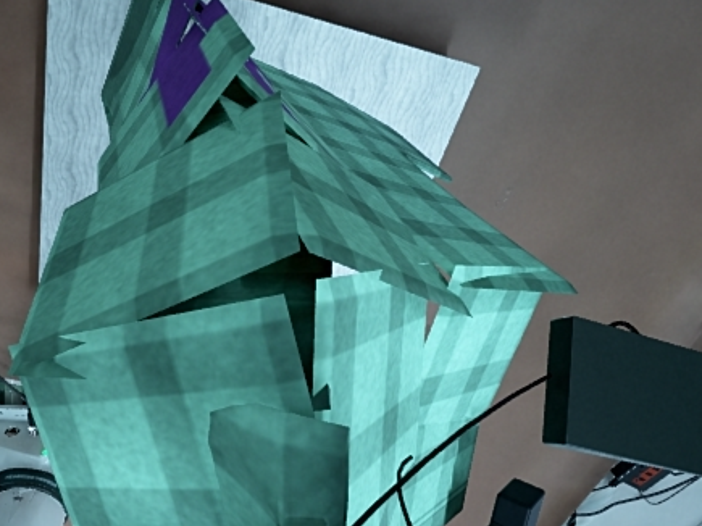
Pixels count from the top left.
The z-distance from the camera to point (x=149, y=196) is 16.5 centimetres.
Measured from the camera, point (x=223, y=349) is 11.7 centimetres away.
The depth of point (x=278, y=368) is 11.4 centimetres.
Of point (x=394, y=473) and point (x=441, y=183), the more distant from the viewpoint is point (x=441, y=183).
